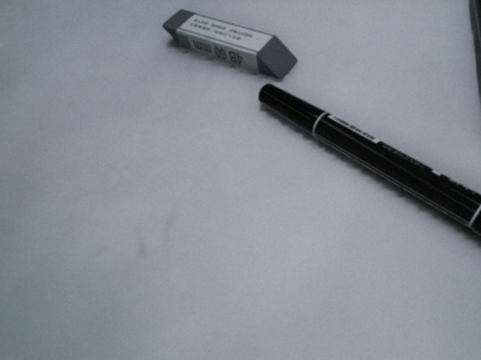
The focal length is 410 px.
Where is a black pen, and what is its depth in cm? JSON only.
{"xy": [419, 181], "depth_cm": 12.9}
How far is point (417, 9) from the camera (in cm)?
20.1
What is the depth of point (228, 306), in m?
0.12
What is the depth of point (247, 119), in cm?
16.5
